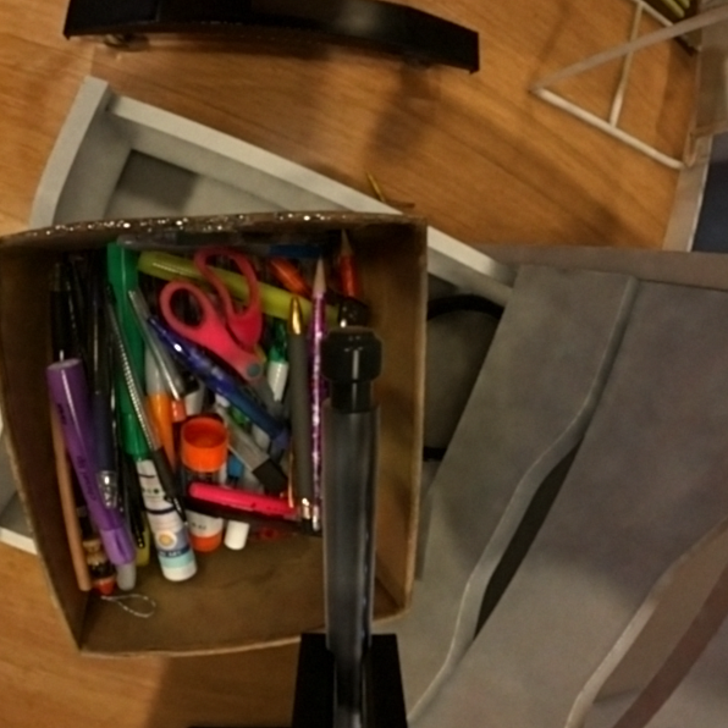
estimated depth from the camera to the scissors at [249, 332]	10.0 inches.
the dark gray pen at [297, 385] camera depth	10.2 inches.
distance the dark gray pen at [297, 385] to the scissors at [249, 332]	1.5 inches.
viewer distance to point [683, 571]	11.8 inches.
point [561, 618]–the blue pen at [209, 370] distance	8.7 inches.
